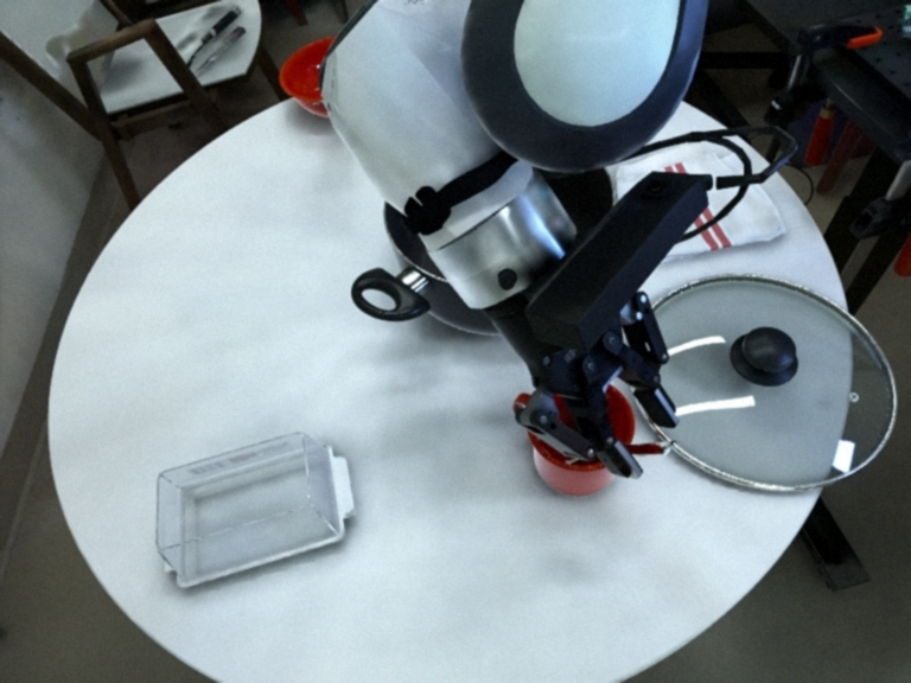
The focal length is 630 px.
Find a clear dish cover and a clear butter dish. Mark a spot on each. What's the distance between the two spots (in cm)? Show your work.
Clear dish cover: pixel (271, 493), depth: about 53.6 cm
Clear butter dish: pixel (339, 487), depth: about 59.5 cm
Gap across the image: about 4.9 cm
Depth gap = 59.5 - 53.6 = 5.9 cm
Distance = sqrt(gap across the image^2 + depth gap^2) = sqrt(4.9^2 + 5.9^2) = 7.7 cm
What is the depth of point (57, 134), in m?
1.826
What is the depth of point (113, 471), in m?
0.657
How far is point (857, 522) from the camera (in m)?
1.232
